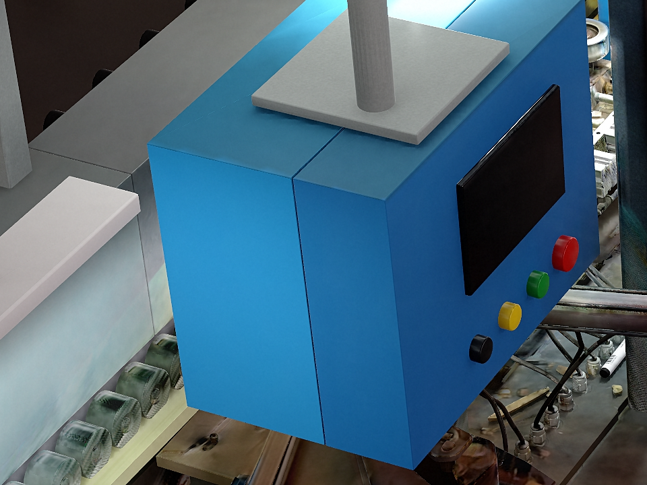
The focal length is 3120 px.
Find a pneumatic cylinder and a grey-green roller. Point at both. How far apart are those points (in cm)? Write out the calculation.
Pneumatic cylinder: at (608, 308), depth ≈ 376.4 cm
Grey-green roller: at (108, 405), depth ≈ 362.1 cm
Difference in the image plane ≈ 59.7 cm
Depth difference = 376.4 - 362.1 = 14.3 cm
Distance = √(difference in the image plane² + depth difference²) = √(59.7² + 14.3²) = 61.4 cm
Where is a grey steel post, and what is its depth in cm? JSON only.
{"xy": [638, 125], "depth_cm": 380.7}
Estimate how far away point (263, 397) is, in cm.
333.7
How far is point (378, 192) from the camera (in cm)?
310.5
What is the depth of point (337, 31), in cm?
334.1
